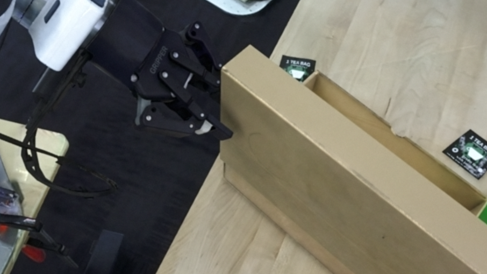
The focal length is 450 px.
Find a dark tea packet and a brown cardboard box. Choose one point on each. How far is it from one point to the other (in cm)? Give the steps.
Dark tea packet: at (467, 149), depth ≈ 75.5 cm
Brown cardboard box: at (338, 158), depth ≈ 41.5 cm
Offset in the image plane ≈ 28.8 cm
Depth offset = 75.5 − 41.5 = 34.0 cm
Straight-line distance = √(offset in the image plane² + depth offset²) = √(28.8² + 34.0²) = 44.6 cm
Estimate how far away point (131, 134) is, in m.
1.732
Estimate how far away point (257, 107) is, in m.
0.451
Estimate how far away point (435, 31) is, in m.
0.866
